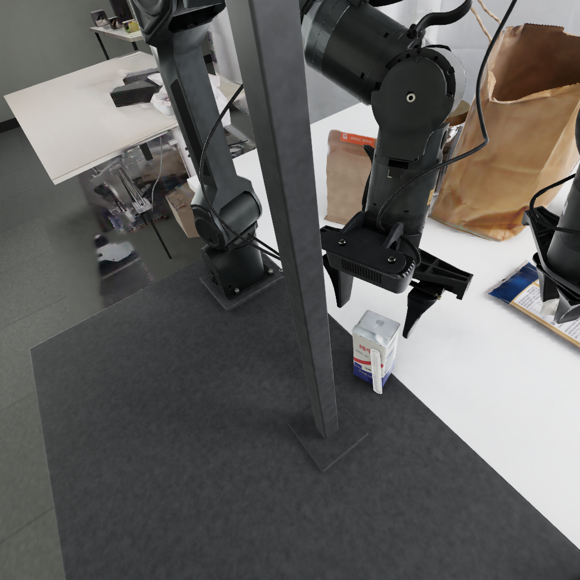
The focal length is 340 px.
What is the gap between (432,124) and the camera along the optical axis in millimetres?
250

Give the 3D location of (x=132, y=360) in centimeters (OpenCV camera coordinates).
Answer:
(-24.6, 11.0, 54.0)

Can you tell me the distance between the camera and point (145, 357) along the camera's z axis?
21.30 inches

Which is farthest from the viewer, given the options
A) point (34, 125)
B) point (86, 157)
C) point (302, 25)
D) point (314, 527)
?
point (34, 125)

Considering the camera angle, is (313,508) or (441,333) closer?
(313,508)

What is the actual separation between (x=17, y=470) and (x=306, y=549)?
4.331 ft

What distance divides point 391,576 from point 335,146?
1.973ft

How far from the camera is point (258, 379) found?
0.488m

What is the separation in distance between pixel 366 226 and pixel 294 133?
0.178 m

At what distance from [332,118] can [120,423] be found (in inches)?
38.71

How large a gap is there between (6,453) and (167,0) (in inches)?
61.07

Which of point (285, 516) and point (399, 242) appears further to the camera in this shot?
point (285, 516)

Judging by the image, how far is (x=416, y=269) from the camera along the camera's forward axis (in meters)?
0.333

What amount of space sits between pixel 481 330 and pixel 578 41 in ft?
1.531

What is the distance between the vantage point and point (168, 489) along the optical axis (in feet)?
1.332

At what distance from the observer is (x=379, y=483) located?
38.0 centimetres

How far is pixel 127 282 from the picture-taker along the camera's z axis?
1775 mm

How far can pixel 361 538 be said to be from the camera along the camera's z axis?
0.350m

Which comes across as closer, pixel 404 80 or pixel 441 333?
pixel 404 80

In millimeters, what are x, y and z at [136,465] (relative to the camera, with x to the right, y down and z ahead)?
(-191, 219, 430)

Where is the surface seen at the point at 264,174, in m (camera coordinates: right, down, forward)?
(-0.013, -0.058, 0.174)

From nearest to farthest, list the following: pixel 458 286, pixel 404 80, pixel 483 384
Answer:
pixel 404 80 < pixel 458 286 < pixel 483 384

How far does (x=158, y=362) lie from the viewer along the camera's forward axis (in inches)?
20.90
